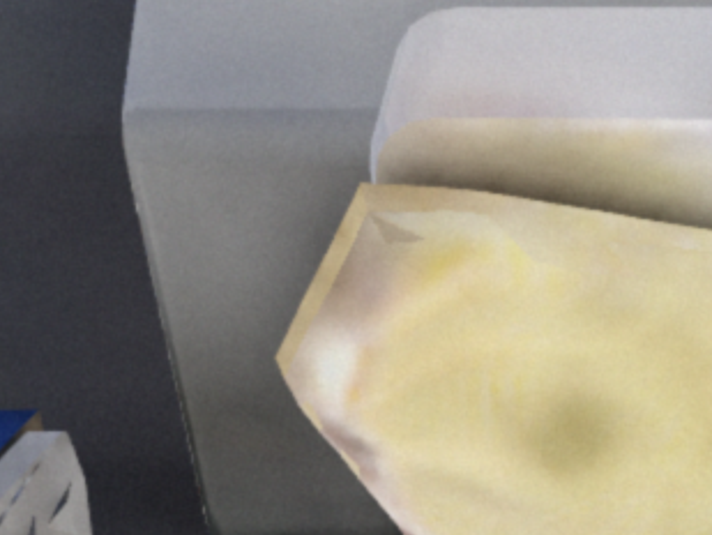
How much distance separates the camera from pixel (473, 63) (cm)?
9.3

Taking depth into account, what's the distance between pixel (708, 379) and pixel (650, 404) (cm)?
0.4

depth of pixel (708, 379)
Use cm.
8.2

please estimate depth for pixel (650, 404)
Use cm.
8.3

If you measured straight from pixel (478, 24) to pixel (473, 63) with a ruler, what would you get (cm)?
0.6

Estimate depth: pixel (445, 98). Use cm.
8.9

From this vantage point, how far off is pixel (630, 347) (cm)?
8.1

